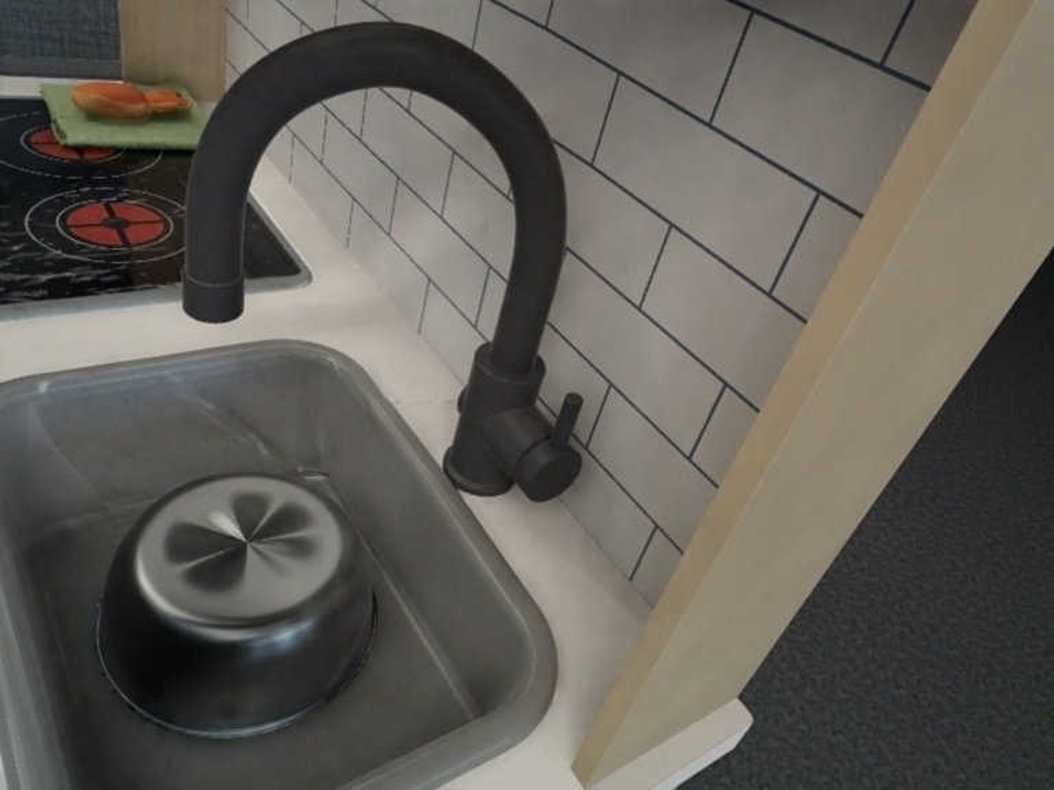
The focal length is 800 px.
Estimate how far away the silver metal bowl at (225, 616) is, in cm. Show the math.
True size ≈ 11.0 cm
Edges: (98, 604), (375, 604)
Apparent size = 375 − 98 = 277 px
Distance from the camera = focal length × true size ÷ apparent size = 800 × 11.0 ÷ 277 = 31.8 cm
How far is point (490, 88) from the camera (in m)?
0.266
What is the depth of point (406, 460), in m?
0.374
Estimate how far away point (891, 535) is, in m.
1.473
